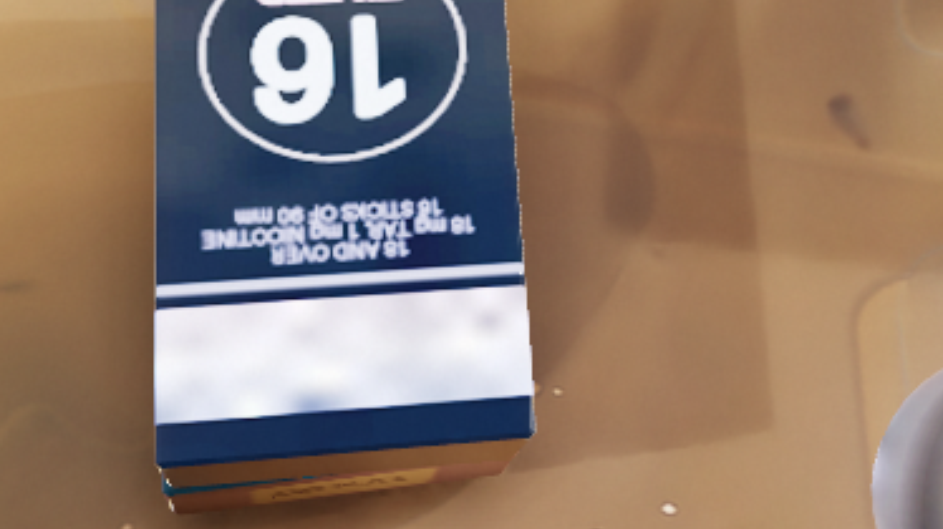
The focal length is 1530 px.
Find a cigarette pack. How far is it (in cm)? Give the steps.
Location: (296, 308)
Edges: (153, 176), (516, 168)
Size in the image = sqrt((516 - 153)^2 + (176 - 168)^2) = 363 px
Real size ≈ 5.5 cm
Distance from the camera = focal length * real size / size in the image = 1530 * 5.5 / 363 = 23.2 cm
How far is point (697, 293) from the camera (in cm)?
28.4
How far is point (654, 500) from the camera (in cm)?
27.2
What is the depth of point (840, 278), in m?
0.29
